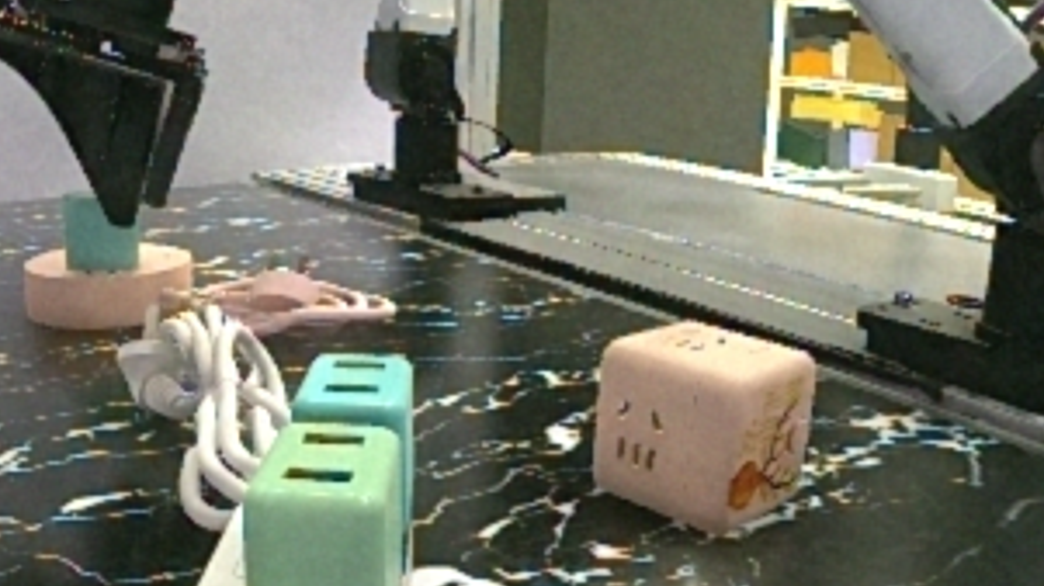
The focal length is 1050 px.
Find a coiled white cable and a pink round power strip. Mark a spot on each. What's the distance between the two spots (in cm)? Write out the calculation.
Coiled white cable: pixel (154, 383), depth ≈ 41.6 cm
Pink round power strip: pixel (161, 272), depth ≈ 56.5 cm
Gap in the image plane ≈ 7.5 cm
Depth gap = 56.5 - 41.6 = 14.9 cm
Distance = √(gap in the image plane² + depth gap²) = √(7.5² + 14.9²) = 16.7 cm
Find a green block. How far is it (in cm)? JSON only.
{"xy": [352, 542], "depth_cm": 18.2}
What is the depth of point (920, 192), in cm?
137.2
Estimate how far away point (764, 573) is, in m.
0.32
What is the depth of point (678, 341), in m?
0.36
